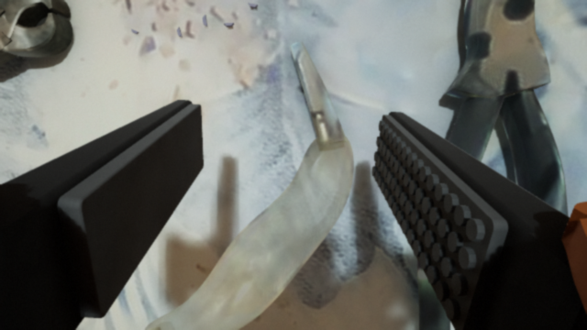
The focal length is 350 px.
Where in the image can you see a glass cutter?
[262,280]

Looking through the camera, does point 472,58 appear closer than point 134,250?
No

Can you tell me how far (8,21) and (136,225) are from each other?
0.149 metres

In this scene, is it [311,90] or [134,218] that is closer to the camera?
[134,218]

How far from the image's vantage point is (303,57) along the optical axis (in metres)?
0.158

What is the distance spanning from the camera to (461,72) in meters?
0.152

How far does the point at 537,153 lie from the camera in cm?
14.8

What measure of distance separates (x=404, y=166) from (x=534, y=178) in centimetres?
10.4

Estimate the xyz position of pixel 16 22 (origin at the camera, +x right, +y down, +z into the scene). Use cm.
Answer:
(-12.0, -6.2, 15.1)

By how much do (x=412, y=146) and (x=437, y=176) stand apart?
0.015 meters

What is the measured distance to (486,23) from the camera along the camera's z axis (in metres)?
0.149

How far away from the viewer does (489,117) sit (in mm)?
146

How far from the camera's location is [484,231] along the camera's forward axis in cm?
4.8

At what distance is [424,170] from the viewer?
0.221 ft

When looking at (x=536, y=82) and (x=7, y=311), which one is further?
(x=536, y=82)

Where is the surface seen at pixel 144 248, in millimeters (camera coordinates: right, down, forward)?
(-28, 16, 66)

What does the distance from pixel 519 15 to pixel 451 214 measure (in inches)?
5.13

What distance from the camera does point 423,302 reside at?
157 millimetres
